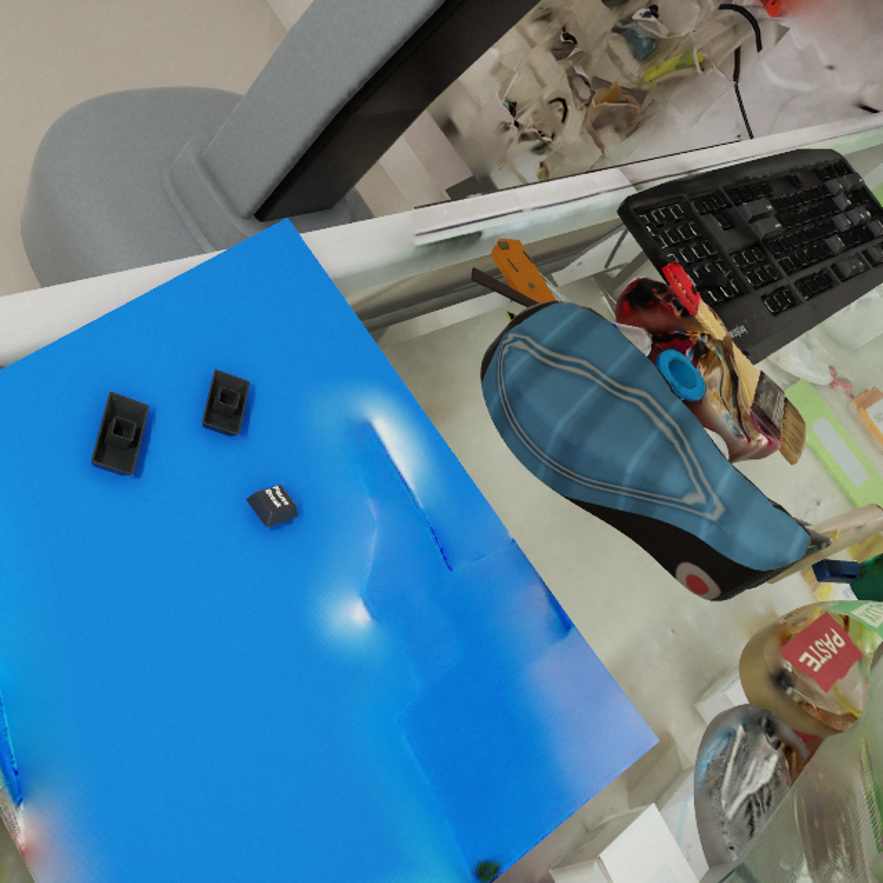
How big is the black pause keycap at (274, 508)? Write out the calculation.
Real size ≈ 1.7 cm
Edge pixels: (262, 490), (284, 521)
Size in the image = √((284 − 262)² + (521 − 490)²) = 38 px
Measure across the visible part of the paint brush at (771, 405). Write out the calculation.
Real size ≈ 9.7 cm
Edge pixels: (732, 346), (802, 451)
Size in the image = √((802 − 732)² + (451 − 346)²) = 126 px
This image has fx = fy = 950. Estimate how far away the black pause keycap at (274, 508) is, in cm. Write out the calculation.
Distance from the camera = focal length × real size ÷ size in the image = 950 × 1.7 ÷ 38 = 42.5 cm
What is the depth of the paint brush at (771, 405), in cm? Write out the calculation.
Distance from the camera = focal length × real size ÷ size in the image = 950 × 9.7 ÷ 126 = 73.1 cm
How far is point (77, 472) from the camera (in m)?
0.394
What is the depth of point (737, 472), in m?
0.535
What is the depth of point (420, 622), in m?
0.450
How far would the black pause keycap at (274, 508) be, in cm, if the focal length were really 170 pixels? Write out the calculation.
Distance from the camera = focal length × real size ÷ size in the image = 170 × 1.7 ÷ 38 = 7.6 cm
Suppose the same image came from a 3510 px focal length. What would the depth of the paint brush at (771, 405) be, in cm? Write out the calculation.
Distance from the camera = focal length × real size ÷ size in the image = 3510 × 9.7 ÷ 126 = 270.2 cm
